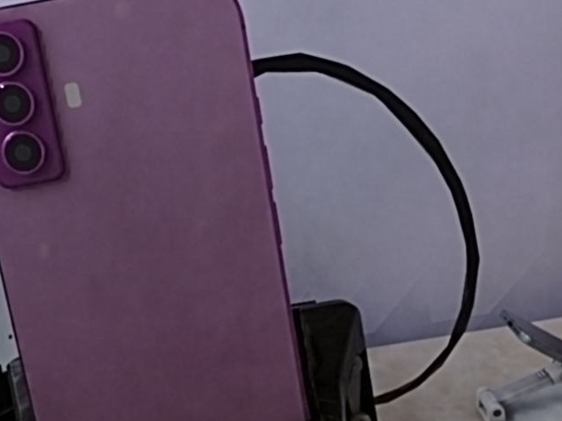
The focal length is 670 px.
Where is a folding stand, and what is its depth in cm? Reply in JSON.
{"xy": [506, 411], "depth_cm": 66.7}
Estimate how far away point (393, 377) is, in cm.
78.1
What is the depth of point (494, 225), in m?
0.85
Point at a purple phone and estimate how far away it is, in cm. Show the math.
Pixel: (185, 379)
Edge pixels: (6, 299), (281, 248)
Apparent size = √((281 - 6)² + (299 - 248)²) = 280 px
Real size ≈ 7.1 cm
Depth = focal length × real size / apparent size = 670 × 7.1 / 280 = 17.0 cm
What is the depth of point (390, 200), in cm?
84.0
